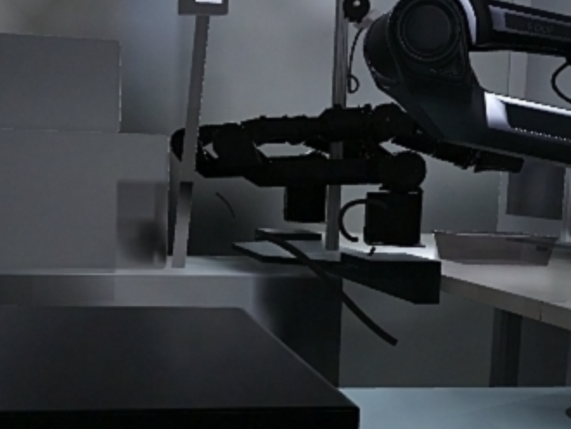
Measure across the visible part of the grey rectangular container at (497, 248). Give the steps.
Actual size ≈ 19.9 cm
Edge pixels: (436, 246), (551, 250)
Size in the image = √((551 − 436)² + (250 − 246)²) = 115 px
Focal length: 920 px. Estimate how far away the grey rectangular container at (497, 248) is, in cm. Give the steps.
Depth = focal length × actual size / size in the image = 920 × 19.9 / 115 = 159.2 cm
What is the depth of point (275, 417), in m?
0.30
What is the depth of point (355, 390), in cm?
63.3
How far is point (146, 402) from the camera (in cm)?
30.3
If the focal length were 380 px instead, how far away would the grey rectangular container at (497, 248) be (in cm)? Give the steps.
Depth = focal length × actual size / size in the image = 380 × 19.9 / 115 = 65.8 cm
